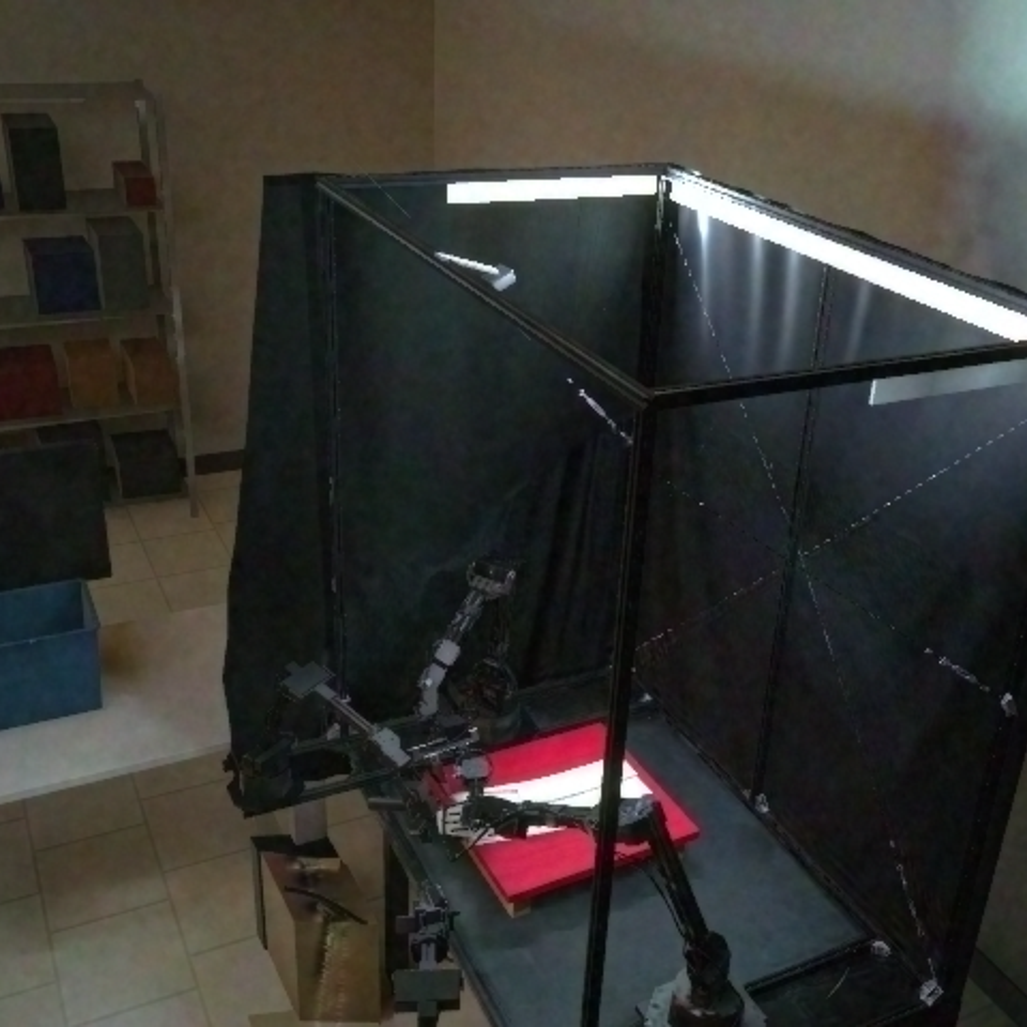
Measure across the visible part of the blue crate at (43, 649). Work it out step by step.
Actual span ≈ 33.3 cm
Edges: (5, 590), (33, 723)
Span in the image = √((33 - 5)² + (723 - 590)²) = 136 px
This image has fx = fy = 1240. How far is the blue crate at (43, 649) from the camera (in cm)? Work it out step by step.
Distance = focal length × actual span / span in the image = 1240 × 33.3 / 136 = 303.6 cm
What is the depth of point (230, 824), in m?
3.719
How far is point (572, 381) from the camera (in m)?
2.788
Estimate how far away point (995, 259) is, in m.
2.885
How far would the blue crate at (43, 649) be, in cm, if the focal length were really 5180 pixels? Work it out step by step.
Distance = focal length × actual span / span in the image = 5180 × 33.3 / 136 = 1268.3 cm
